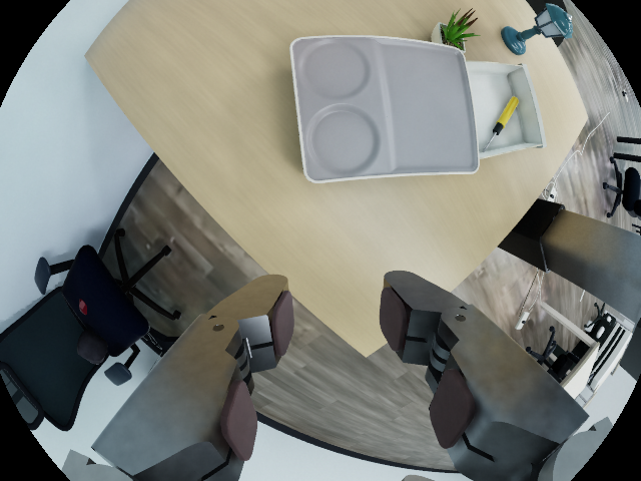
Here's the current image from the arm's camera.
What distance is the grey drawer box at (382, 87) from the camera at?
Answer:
25.8 cm
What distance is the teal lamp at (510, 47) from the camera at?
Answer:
28.4 cm
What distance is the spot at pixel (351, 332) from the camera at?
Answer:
46.3 cm
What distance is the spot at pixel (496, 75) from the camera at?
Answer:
30.9 cm
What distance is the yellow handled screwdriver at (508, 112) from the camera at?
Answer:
31.6 cm
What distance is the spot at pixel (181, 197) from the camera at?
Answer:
108.7 cm
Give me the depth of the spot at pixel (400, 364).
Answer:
149.6 cm
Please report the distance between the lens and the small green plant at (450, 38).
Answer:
25.3 cm
